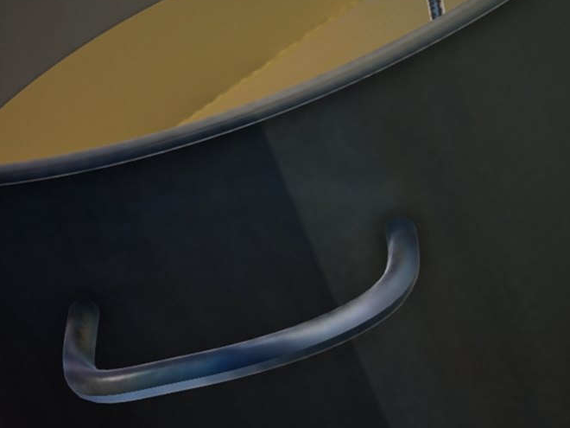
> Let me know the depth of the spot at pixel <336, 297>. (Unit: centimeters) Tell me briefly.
Roughly 82.2 cm from the viewpoint.
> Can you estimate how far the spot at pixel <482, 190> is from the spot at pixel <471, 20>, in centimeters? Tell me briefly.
Around 6.3 cm, point to point.
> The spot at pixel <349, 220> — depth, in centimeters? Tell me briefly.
Approximately 80.8 cm.
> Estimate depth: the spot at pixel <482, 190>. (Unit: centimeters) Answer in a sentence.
It's 81.8 cm away.
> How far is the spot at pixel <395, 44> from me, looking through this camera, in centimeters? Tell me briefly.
Maybe 78.0 cm.
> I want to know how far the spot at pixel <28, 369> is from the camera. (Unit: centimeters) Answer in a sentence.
That's 86.1 cm.
